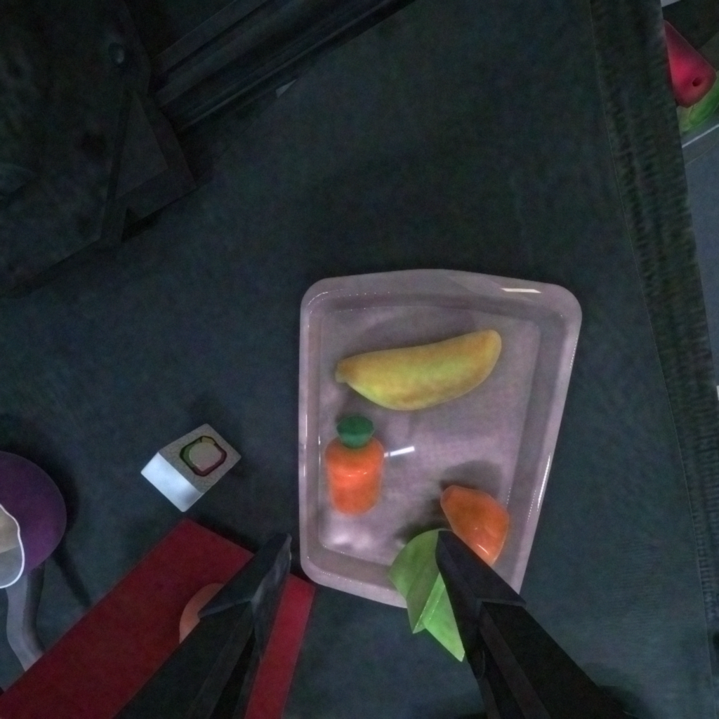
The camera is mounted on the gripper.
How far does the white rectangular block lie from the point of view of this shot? 0.135m.
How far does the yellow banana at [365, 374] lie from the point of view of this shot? 0.113m.
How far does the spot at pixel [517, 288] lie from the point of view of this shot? 0.112m.
